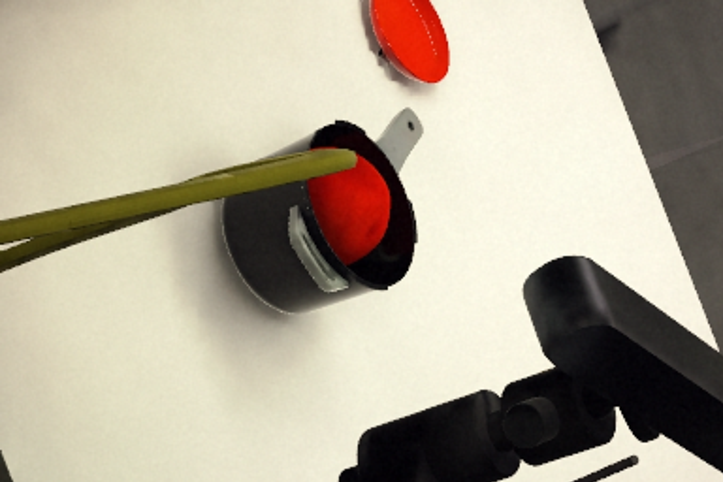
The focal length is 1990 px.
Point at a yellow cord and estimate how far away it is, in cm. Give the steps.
Position in the image: (247, 177)
Opposite edges: (14, 242), (330, 148)
Apparent size = √((330 − 14)² + (242 − 148)²) = 330 px
Physical size ≈ 8.4 cm
Distance from the camera = focal length × physical size ÷ apparent size = 1990 × 8.4 ÷ 330 = 50.7 cm
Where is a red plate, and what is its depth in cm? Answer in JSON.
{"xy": [411, 53], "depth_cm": 157.9}
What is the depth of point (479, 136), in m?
1.634
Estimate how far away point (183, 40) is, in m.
1.345
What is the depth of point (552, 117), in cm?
175.1
